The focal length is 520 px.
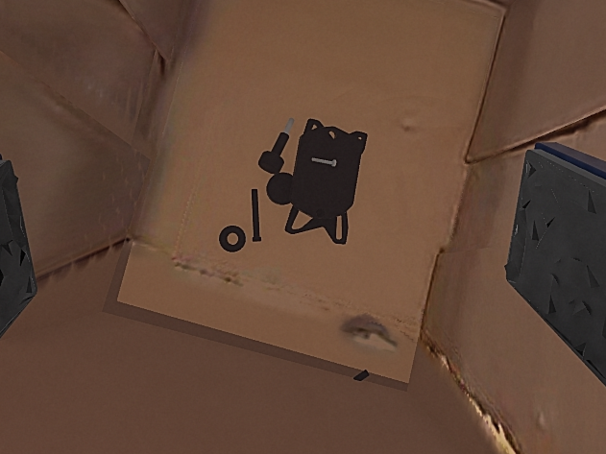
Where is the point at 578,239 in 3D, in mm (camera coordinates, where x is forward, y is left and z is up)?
(75, -39, -2)

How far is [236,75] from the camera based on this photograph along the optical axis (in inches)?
17.71

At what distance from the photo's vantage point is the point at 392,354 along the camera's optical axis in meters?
0.452

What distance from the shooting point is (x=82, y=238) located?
13.86 inches

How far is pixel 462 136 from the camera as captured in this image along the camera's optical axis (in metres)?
0.461

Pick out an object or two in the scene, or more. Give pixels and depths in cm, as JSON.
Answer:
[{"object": "thick black ring", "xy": [239, 245], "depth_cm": 43.8}, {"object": "thumb screw", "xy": [273, 157], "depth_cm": 42.9}, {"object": "short black cylinder", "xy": [280, 192], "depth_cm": 44.0}]

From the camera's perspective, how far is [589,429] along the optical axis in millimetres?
217

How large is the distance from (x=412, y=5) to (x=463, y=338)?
29.4 centimetres

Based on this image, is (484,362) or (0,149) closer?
(0,149)

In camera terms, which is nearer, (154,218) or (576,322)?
(576,322)

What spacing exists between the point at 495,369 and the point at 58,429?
23.3 centimetres

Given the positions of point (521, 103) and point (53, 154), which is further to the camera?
point (521, 103)

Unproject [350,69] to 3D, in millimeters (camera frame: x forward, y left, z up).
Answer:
(457, -42, 140)

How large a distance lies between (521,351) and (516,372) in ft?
0.039

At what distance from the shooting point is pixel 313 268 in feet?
1.474

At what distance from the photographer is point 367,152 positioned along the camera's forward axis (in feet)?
1.494

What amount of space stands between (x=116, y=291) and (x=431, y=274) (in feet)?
0.897

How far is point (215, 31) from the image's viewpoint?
1.476 ft
